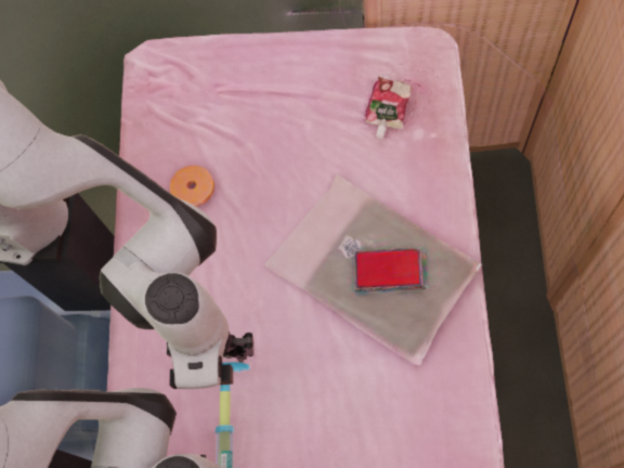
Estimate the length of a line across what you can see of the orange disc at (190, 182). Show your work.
Physical size ≈ 9.0 cm
Opposite edges: (174, 174), (212, 193)
Size in the image = √((212 - 174)² + (193 - 174)²) = 42 px
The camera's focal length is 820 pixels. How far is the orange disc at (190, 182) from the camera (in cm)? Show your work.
Distance = focal length · physical size / size in the image = 820 · 9.0 / 42 = 175.7 cm
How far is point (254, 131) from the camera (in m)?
1.71
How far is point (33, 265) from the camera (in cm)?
165.9
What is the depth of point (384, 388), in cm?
151.8
